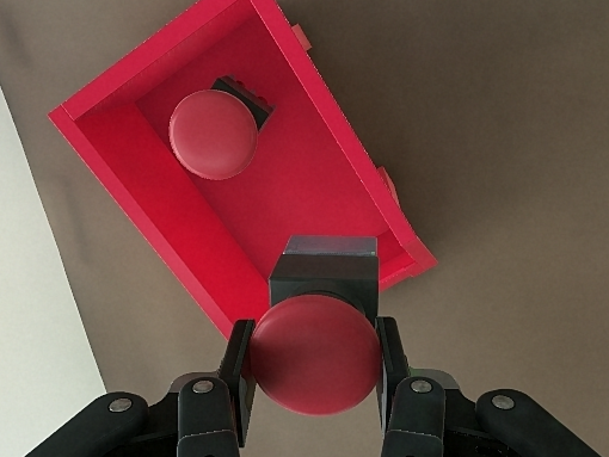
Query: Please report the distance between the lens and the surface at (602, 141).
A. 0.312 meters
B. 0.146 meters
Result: A.
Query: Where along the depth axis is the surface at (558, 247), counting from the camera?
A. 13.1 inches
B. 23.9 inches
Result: A.
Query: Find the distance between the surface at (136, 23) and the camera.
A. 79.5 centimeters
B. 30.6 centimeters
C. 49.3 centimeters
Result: B.
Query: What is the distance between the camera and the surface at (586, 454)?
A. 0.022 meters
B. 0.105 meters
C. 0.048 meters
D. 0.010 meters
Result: B.
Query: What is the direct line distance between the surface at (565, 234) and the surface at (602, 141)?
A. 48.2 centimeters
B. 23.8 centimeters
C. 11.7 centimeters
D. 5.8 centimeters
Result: D.
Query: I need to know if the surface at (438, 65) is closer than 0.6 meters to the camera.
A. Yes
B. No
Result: A.
